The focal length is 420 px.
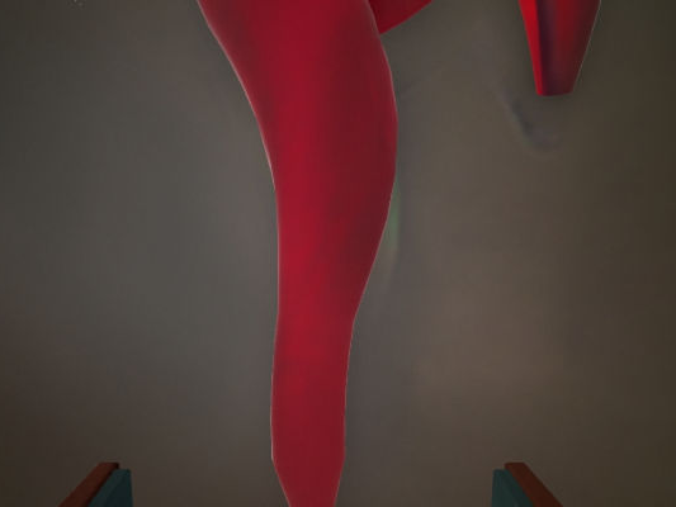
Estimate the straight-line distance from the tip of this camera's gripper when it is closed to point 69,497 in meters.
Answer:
0.05

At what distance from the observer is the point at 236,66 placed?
212 mm

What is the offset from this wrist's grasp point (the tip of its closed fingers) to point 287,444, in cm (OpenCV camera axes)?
(-2.2, 5.1, 12.4)

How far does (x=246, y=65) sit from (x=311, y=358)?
15.1 cm

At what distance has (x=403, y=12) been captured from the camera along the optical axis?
0.22 meters

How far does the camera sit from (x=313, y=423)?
0.23 m

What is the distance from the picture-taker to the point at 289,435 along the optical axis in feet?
0.74

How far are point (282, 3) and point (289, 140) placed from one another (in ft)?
0.20

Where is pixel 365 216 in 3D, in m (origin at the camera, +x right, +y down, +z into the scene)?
(0.013, -0.018, 0.203)

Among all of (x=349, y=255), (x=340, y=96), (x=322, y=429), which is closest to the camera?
(x=340, y=96)

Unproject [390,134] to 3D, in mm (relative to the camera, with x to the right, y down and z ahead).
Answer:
(25, -57, 204)

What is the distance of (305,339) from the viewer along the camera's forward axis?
0.22 metres

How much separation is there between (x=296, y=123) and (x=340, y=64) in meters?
0.03

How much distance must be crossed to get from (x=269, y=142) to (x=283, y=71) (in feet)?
0.11

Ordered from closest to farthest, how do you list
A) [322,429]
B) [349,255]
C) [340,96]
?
[340,96]
[349,255]
[322,429]

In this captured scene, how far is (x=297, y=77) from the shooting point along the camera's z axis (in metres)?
0.19

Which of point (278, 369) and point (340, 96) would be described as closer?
point (340, 96)

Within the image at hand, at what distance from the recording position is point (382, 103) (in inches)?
7.87

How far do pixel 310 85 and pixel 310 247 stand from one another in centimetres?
7.4

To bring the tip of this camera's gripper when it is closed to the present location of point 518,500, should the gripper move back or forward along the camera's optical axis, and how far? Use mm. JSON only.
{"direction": "back", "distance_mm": 22}

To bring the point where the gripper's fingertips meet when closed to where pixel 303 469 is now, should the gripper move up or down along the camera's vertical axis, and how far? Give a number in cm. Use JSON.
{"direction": "down", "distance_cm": 6.4}

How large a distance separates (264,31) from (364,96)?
55 mm

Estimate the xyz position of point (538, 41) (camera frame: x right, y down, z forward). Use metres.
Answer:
(0.098, -0.105, 0.211)

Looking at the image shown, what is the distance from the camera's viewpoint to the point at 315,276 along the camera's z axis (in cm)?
21.0

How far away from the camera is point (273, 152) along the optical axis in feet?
0.67

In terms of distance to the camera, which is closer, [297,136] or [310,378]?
[297,136]

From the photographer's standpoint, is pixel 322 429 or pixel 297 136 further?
pixel 322 429
